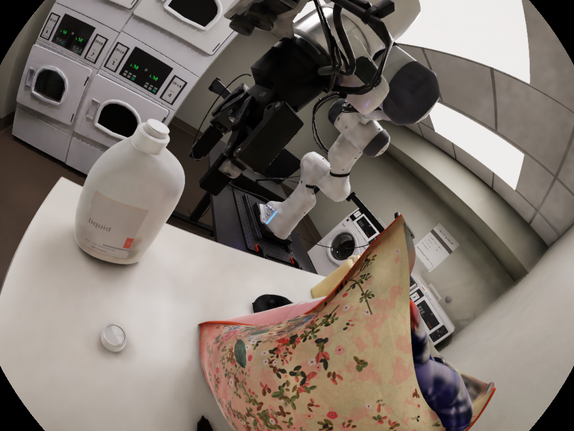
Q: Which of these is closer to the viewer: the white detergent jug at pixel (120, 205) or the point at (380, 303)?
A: point at (380, 303)
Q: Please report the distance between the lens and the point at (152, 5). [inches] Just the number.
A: 29.4
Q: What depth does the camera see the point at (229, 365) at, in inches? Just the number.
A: 9.2
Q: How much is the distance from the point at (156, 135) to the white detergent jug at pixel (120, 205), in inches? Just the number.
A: 4.8
